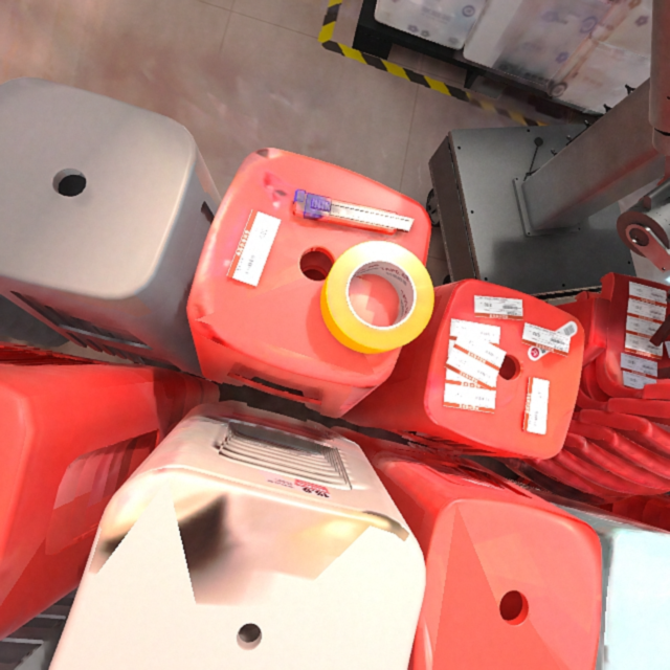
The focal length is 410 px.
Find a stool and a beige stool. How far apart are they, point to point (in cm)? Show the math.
Stool: pixel (486, 429), depth: about 70.2 cm
Beige stool: pixel (284, 538), depth: about 37.7 cm
Difference in the image plane: about 30.7 cm
Depth difference = 70.2 - 37.7 = 32.5 cm
Total distance = sqrt(difference in the image plane^2 + depth difference^2) = sqrt(30.7^2 + 32.5^2) = 44.7 cm
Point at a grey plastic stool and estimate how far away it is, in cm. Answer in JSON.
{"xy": [152, 223], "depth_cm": 53.8}
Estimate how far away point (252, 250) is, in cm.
51.0
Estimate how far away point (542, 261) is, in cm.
120.0
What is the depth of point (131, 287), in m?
0.519
